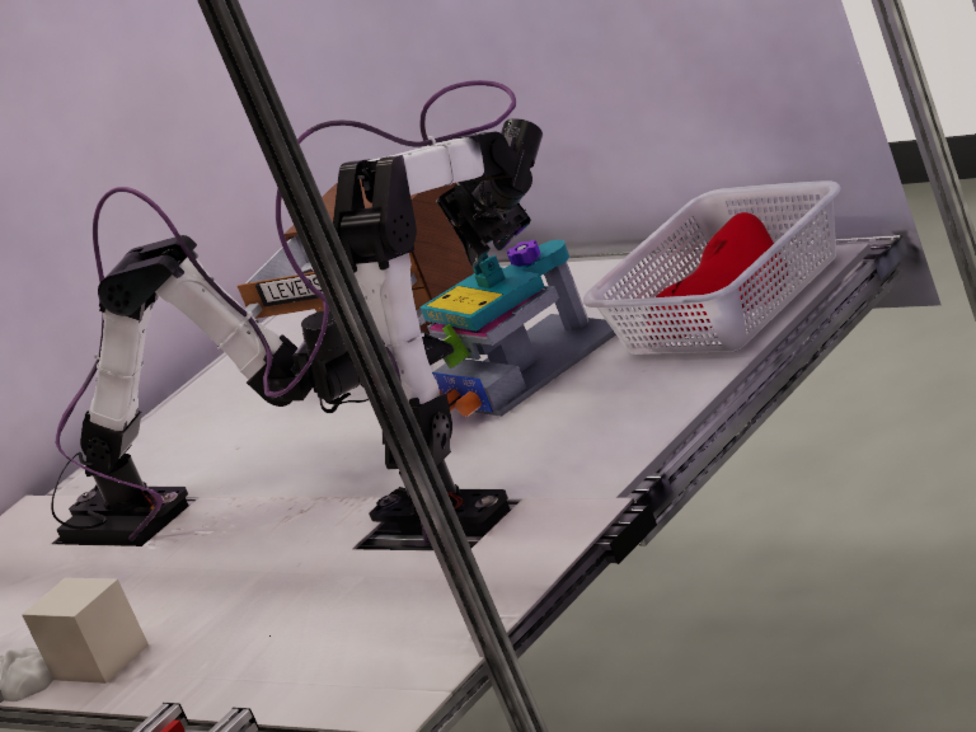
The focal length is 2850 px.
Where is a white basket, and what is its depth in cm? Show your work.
Position in the image: (733, 324)
Endpoints: (629, 350), (820, 180)
Size in the image = √((820 − 629)² + (350 − 180)²) = 256 px
Actual size ≈ 37.0 cm
Depth = focal length × actual size / size in the image = 2850 × 37.0 / 256 = 411.9 cm
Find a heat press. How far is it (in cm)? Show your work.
Position in the image: (539, 357)
Endpoints: (474, 271), (551, 381)
Size in the image = √((551 − 474)² + (381 − 271)²) = 134 px
Actual size ≈ 19.6 cm
Depth = focal length × actual size / size in the image = 2850 × 19.6 / 134 = 416.9 cm
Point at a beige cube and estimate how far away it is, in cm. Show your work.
Position in the image: (102, 628)
Endpoints: (40, 652), (131, 608)
Size in the image = √((131 − 40)² + (652 − 608)²) = 101 px
Actual size ≈ 13.4 cm
Depth = focal length × actual size / size in the image = 2850 × 13.4 / 101 = 378.1 cm
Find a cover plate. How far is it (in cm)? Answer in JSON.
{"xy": [465, 300], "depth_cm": 407.1}
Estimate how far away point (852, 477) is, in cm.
518.4
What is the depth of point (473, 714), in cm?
489.1
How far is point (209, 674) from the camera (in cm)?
359.8
